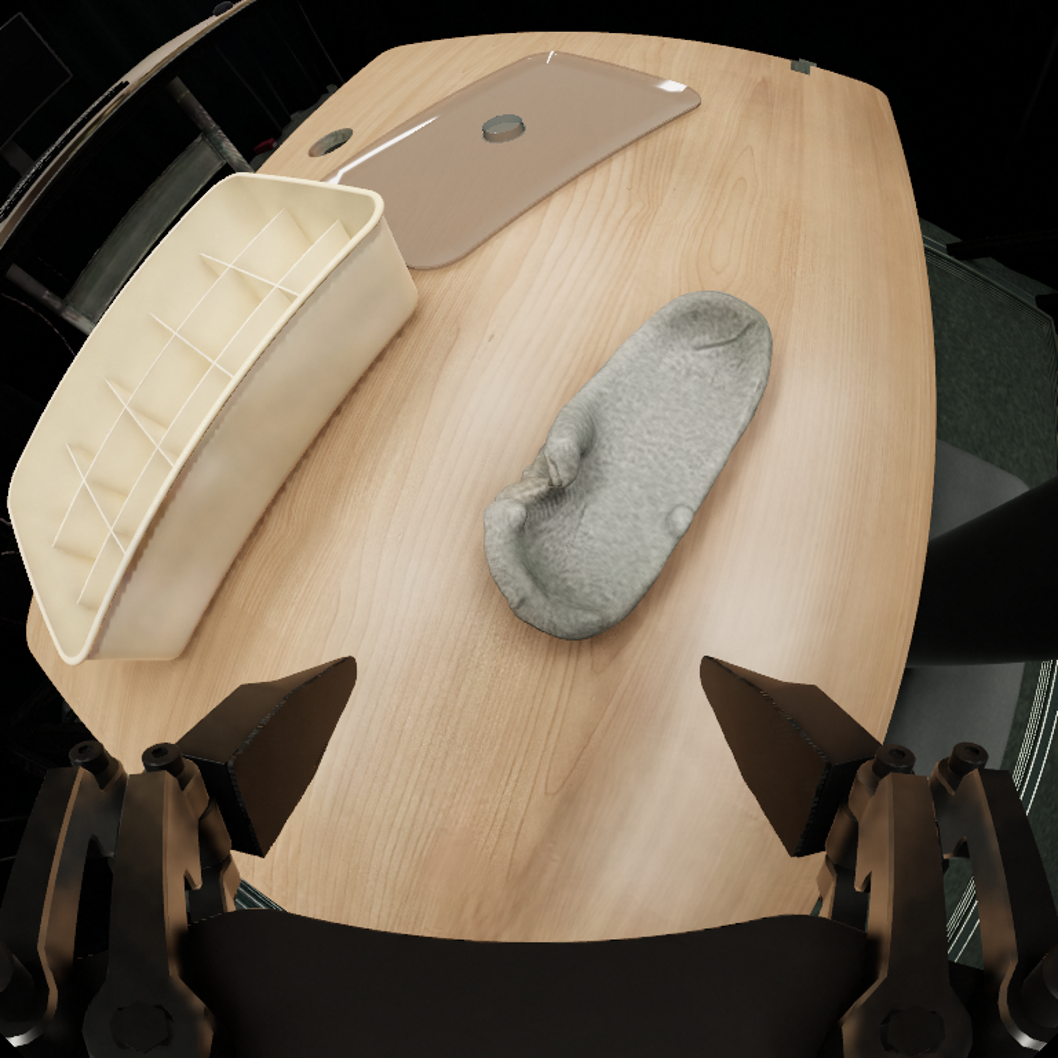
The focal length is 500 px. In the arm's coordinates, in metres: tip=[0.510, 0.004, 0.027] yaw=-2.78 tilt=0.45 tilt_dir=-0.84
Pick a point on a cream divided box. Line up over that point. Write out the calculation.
Cream divided box: pixel (291, 265)
Where the gripper would land: (564, 660)
Error right in the picture ≈ -0.183 m
Error up in the picture ≈ 0.257 m
Picture right, in the arm's axes = (cos(yaw), sin(yaw)) = (cos(-2.78), sin(-2.78)) = (-0.935, -0.354)
Picture up, in the arm's axes = (-sin(yaw), cos(yaw)) = (0.354, -0.935)
Move = error right · picture right + error up · picture up = -0.183 · (-0.935, -0.354) + 0.257 · (0.354, -0.935) = (0.262, -0.176) m
Target = tip + move = (0.510, 0.004) + (0.262, -0.176) = (0.772, -0.172) m
Length of the move = √(0.262² + (-0.176)²) = 0.316 m
Lined up before the move (within 0.02 m)? 0.316 ≥ 0.02, so no
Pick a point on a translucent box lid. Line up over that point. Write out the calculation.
Translucent box lid: pixel (518, 130)
Where the gripper would land: (564, 660)
Error right in the picture ≈ -0.021 m
Error up in the picture ≈ 0.375 m
Picture right, in the arm's axes = (cos(yaw), sin(yaw)) = (cos(-2.78), sin(-2.78)) = (-0.935, -0.354)
Picture up, in the arm's axes = (-sin(yaw), cos(yaw)) = (0.354, -0.935)
Move = error right · picture right + error up · picture up = -0.021 · (-0.935, -0.354) + 0.375 · (0.354, -0.935) = (0.152, -0.343) m
Target = tip + move = (0.510, 0.004) + (0.152, -0.343) = (0.662, -0.339) m
Length of the move = √(0.152² + (-0.343)²) = 0.375 m
Lined up before the move (within 0.02 m)? 0.375 ≥ 0.02, so no
